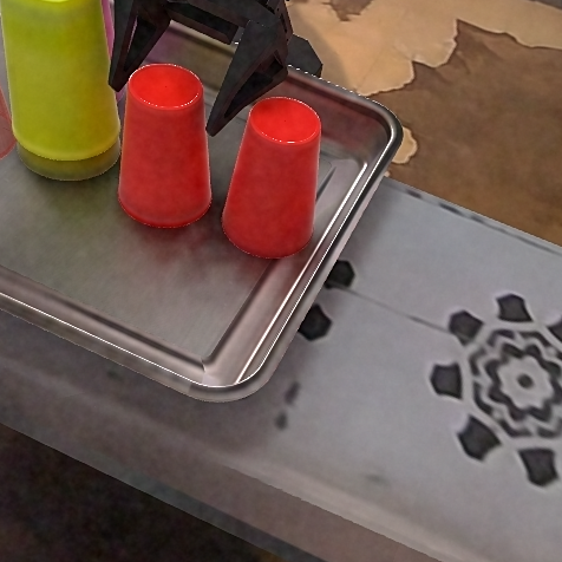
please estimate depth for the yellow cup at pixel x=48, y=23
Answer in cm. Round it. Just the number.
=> 50
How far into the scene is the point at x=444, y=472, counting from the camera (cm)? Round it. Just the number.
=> 48
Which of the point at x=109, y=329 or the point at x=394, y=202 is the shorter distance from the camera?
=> point at x=109, y=329
